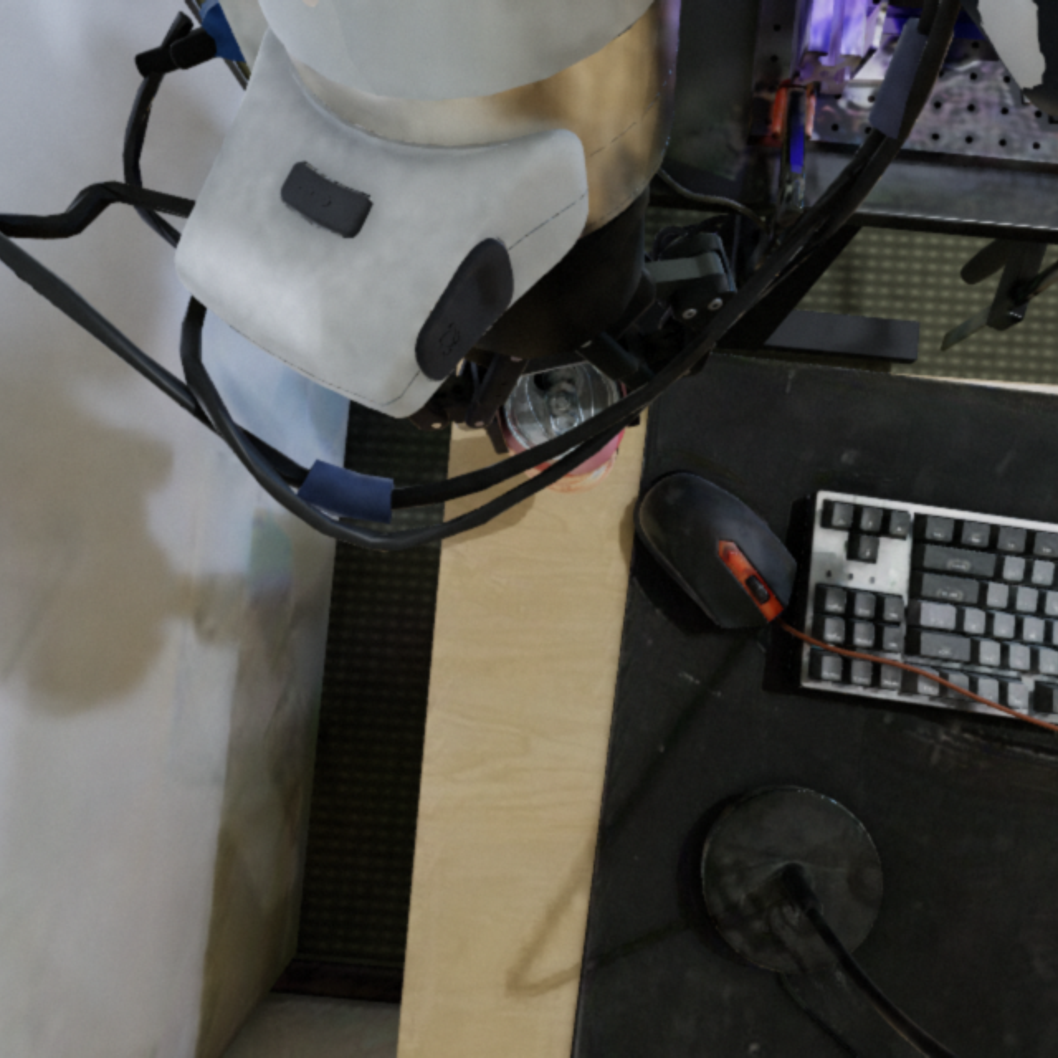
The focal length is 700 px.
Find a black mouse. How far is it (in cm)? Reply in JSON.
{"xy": [728, 569], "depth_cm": 44.5}
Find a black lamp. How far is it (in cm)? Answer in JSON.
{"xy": [771, 848], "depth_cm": 45.2}
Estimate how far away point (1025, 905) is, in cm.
46.8
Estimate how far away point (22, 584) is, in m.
0.541
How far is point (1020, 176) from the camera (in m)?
0.534
